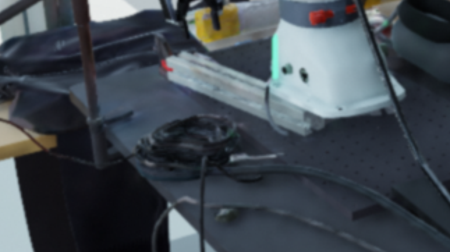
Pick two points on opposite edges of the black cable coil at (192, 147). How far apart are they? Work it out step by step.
Physical span ≈ 15.8 cm
Opposite edges: (136, 164), (238, 134)
Apparent span = √((238 − 136)² + (164 − 134)²) = 106 px
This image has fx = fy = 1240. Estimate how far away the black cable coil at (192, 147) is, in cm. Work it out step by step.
Depth = focal length × physical span ÷ apparent span = 1240 × 15.8 ÷ 106 = 184.8 cm
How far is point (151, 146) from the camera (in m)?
1.768
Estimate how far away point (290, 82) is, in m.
1.852
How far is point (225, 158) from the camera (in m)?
1.755
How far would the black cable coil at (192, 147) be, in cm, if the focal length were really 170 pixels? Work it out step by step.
Depth = focal length × physical span ÷ apparent span = 170 × 15.8 ÷ 106 = 25.3 cm
